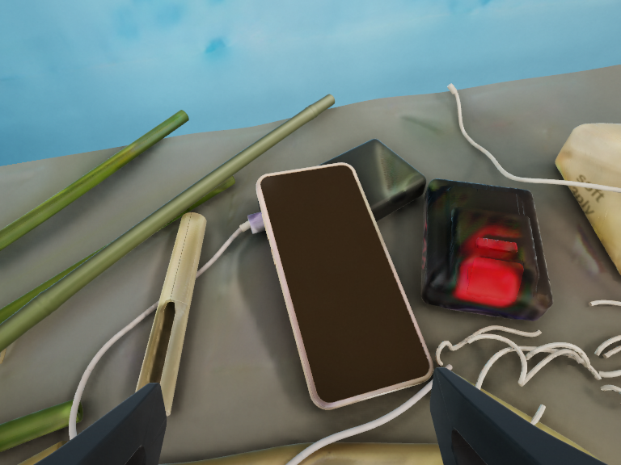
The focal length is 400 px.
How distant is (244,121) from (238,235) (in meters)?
0.713

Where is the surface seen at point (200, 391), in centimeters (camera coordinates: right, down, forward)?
(-6.9, 10.1, 25.6)

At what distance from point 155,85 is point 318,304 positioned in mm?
771

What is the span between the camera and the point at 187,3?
75.4cm

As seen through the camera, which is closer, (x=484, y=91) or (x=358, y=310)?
(x=358, y=310)

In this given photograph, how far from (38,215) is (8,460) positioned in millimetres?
174

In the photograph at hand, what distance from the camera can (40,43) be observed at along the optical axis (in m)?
0.741

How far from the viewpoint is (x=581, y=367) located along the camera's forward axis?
0.263 meters

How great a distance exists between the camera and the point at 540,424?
8.89 inches

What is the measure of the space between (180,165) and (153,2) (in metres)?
0.536

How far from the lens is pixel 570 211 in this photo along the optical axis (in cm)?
34.6

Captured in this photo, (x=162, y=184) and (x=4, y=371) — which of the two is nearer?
(x=4, y=371)

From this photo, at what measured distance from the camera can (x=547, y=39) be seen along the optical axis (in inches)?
40.67

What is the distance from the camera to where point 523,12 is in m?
0.956

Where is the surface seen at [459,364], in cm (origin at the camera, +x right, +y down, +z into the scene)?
(9.8, 8.7, 26.5)

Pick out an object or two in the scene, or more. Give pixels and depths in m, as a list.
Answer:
- black red drill battery (475, 264): 0.260 m
- white charging cable (408, 404): 0.232 m
- smartphone (379, 352): 0.253 m
- thin green bamboo stick (20, 321): 0.251 m

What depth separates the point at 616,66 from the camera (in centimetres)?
46.4

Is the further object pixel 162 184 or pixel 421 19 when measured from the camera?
pixel 421 19
